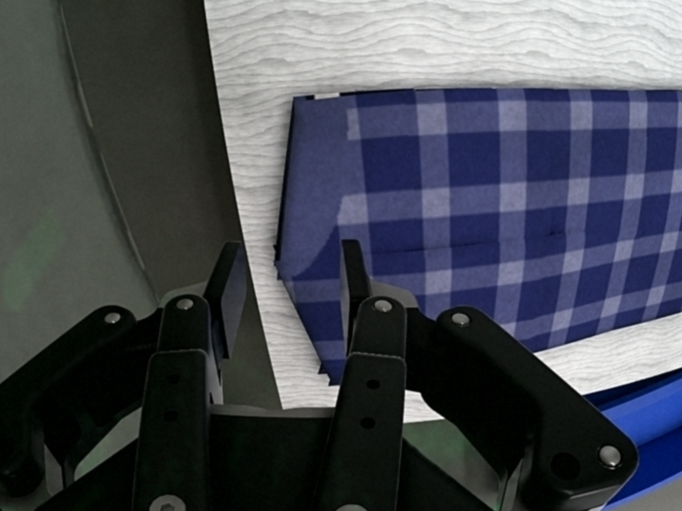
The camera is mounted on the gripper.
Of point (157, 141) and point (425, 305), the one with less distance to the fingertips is point (425, 305).
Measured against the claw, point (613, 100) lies right.
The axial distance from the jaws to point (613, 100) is 2.0 in.
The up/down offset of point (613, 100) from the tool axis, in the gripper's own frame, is 2.4 in up.
